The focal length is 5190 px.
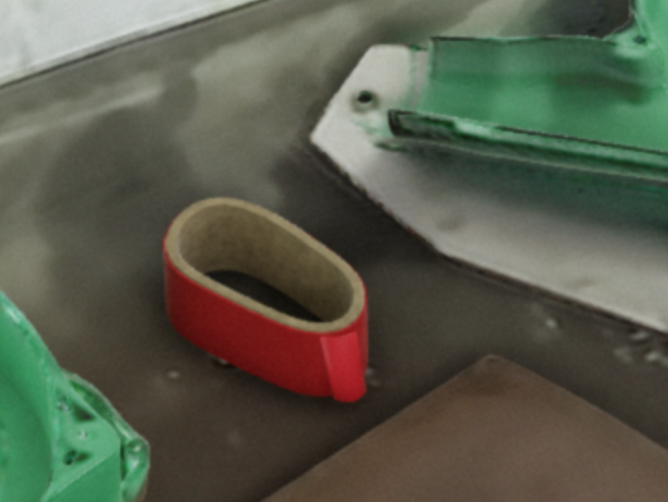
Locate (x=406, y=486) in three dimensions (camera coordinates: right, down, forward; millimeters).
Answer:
(20, 66, 1452)

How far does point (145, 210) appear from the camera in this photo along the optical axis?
1.55 m

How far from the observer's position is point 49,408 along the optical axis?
1.30 m

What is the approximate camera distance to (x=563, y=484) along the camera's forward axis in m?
1.45

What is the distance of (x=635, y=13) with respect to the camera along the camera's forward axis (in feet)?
5.11

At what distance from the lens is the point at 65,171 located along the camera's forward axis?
154.6cm

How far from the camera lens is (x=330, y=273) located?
149.7cm

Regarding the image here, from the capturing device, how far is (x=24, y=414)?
1318mm

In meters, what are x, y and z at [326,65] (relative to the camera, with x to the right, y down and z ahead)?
(-0.002, -0.057, 1.587)

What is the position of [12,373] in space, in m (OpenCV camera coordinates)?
(-0.082, 0.031, 1.325)

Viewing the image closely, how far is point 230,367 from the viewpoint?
4.922ft

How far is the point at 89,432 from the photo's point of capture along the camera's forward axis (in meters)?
1.28
